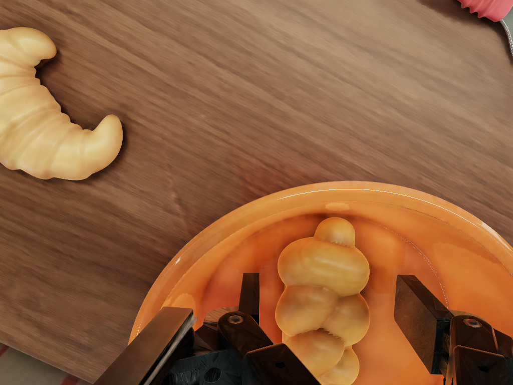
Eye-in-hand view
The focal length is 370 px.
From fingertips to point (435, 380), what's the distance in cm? 7.6
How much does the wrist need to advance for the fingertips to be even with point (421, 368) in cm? 0.6
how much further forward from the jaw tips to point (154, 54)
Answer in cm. 0.8
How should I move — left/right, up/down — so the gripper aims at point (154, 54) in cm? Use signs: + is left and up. 7.4, 10.2
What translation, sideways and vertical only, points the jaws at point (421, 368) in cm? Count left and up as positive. -5.0, -4.4
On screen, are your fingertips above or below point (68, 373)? above
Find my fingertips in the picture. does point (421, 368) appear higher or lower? lower
